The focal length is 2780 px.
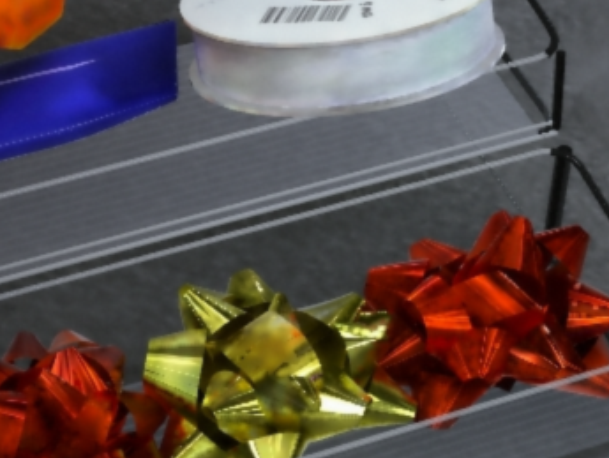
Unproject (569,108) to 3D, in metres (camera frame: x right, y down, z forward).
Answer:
(0.076, -0.034, 0.796)

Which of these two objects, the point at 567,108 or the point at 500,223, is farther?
the point at 567,108

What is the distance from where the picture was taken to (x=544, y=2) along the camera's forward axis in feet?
2.727

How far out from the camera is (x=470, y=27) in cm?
69.4

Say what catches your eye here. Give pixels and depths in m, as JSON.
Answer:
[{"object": "white ribbon spool", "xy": [380, 55], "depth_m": 0.681}, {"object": "blue strip", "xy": [39, 119], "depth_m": 0.706}, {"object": "red bow", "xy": [11, 450], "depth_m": 0.637}, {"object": "gold bow", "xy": [293, 372], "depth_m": 0.663}]

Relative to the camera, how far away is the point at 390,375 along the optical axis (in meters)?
0.689

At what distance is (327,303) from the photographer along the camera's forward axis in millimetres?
688

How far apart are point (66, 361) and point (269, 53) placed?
0.302ft

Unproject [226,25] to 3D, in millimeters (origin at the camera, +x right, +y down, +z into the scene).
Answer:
(-19, -51, 696)

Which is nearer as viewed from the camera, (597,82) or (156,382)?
(156,382)

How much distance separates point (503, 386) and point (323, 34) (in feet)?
0.332

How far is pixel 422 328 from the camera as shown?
709mm

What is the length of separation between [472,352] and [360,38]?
0.081 m

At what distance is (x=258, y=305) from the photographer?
0.701 meters

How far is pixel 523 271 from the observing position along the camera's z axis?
706mm

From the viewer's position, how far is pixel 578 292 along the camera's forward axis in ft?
2.287

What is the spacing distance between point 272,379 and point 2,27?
112 mm
